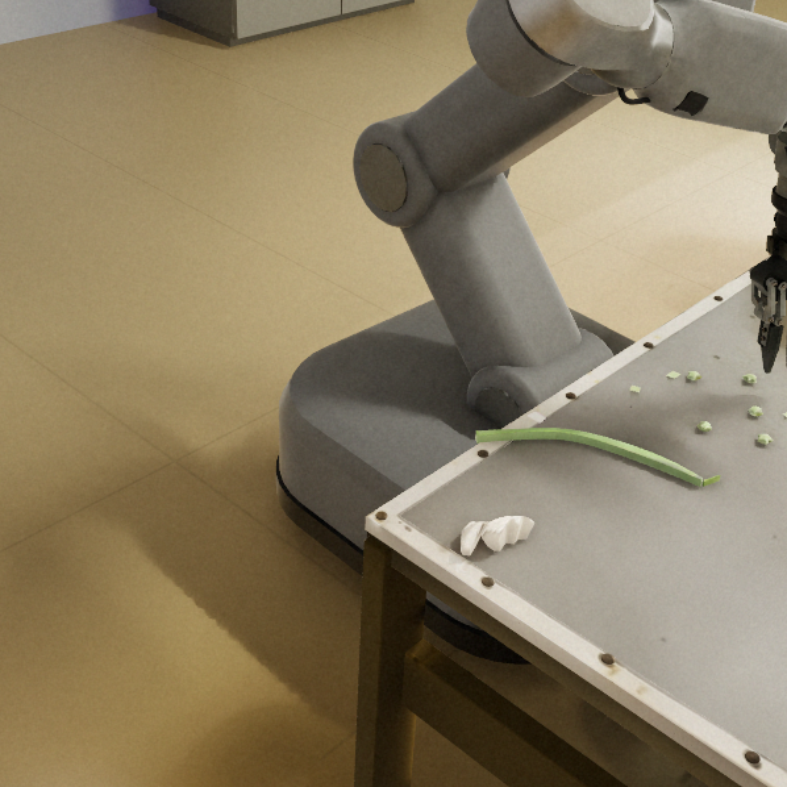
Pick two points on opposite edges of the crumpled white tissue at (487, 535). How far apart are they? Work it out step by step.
True size ≈ 6.6 cm
Opposite edges: (460, 540), (531, 529)
Size in pixels = √((531 − 460)² + (540 − 529)²) = 72 px
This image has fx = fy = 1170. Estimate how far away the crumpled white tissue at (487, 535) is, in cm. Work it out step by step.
Distance from the camera = focal length × true size / size in pixels = 1170 × 6.6 / 72 = 107.2 cm
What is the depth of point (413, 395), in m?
1.726
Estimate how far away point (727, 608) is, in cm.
100.4
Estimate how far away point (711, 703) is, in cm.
91.4
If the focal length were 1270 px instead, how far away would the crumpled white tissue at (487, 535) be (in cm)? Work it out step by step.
Distance from the camera = focal length × true size / size in pixels = 1270 × 6.6 / 72 = 116.4 cm
